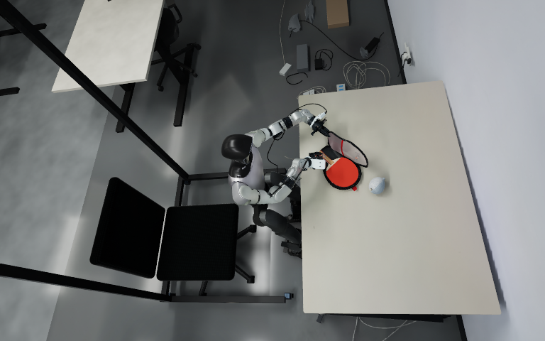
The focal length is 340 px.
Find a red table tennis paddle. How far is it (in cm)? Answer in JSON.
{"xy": [345, 175], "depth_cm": 173.2}
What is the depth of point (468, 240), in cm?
150.5
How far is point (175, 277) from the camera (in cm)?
202.8
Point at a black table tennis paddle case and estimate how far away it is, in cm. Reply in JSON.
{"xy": [356, 156], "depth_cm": 168.8}
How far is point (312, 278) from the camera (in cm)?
157.3
